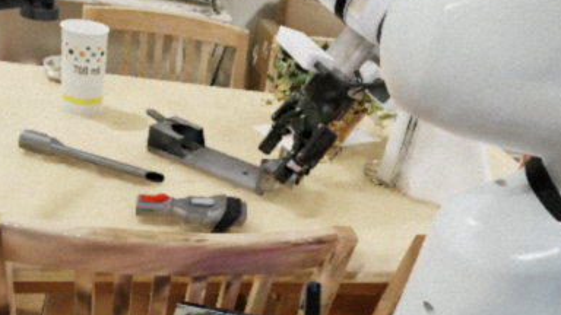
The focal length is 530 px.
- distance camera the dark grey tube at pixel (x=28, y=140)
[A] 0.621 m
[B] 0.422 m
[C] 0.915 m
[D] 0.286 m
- C
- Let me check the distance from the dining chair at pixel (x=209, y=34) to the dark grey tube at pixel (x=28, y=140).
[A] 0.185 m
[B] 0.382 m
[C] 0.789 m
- C
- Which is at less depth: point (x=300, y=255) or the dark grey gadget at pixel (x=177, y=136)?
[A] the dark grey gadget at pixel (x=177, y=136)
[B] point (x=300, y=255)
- B
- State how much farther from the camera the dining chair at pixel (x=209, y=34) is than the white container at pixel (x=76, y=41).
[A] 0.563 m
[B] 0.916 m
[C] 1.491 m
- A
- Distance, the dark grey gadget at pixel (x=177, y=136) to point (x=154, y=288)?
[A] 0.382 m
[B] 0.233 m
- A
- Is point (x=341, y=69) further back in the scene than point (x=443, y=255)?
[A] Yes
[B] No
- A
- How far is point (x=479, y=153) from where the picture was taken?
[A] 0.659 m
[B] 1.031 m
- B
